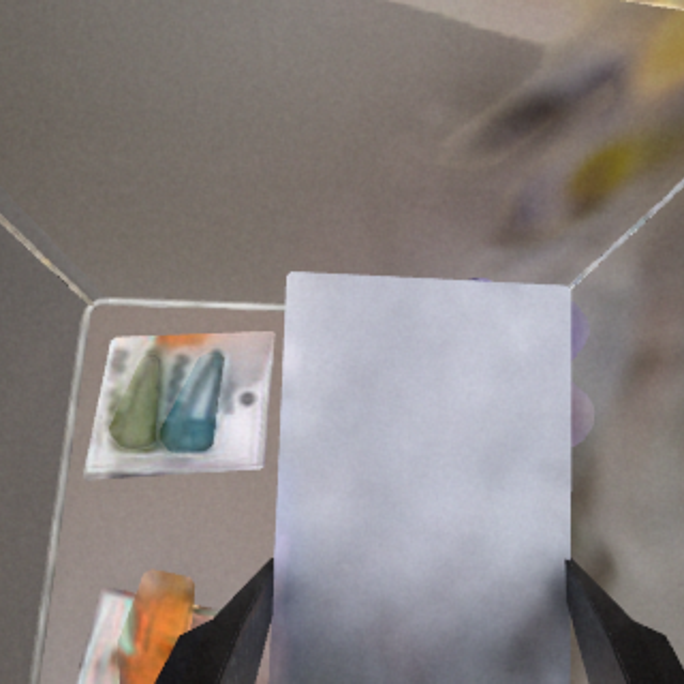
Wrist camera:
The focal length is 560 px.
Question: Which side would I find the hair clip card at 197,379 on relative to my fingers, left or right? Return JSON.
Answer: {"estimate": "left"}

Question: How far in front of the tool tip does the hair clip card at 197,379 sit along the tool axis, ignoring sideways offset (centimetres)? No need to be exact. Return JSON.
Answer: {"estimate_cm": 10}

